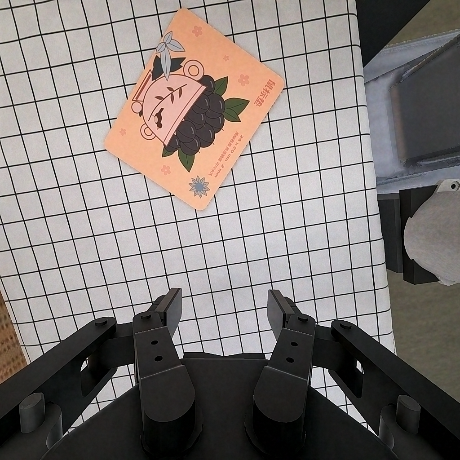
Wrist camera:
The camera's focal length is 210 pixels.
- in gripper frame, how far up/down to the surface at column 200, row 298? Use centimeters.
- down: 10 cm
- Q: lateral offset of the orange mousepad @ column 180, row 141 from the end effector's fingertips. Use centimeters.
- left: 8 cm
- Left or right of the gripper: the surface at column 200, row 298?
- left
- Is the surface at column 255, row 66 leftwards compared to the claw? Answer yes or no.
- no
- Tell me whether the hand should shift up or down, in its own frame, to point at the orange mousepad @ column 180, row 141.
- up
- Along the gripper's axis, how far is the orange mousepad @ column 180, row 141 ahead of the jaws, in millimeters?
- around 230 mm
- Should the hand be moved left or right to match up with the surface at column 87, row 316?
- left
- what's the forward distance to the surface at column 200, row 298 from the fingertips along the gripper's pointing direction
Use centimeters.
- around 24 cm
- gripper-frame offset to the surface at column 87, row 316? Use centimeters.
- left: 26 cm; down: 14 cm; forward: 24 cm
